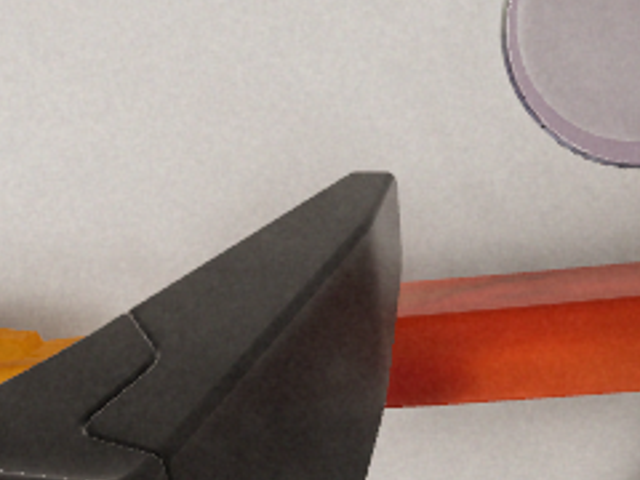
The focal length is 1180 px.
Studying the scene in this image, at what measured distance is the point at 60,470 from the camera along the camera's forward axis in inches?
2.39

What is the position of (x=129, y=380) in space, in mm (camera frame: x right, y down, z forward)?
(-10, 8, 70)

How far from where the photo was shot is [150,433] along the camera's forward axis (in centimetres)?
6.4

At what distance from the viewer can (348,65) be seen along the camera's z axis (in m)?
0.166

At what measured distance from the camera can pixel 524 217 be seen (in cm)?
16.6

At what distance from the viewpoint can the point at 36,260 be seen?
182mm

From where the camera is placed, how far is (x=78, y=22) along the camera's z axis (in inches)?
6.78

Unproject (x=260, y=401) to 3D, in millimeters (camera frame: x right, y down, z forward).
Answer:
(-3, 10, 74)

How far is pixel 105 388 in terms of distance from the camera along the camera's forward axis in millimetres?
69

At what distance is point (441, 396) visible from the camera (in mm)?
152

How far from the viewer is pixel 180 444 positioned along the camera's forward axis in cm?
6.3

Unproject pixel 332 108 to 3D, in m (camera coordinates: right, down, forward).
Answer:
(0.002, -0.019, 0.168)
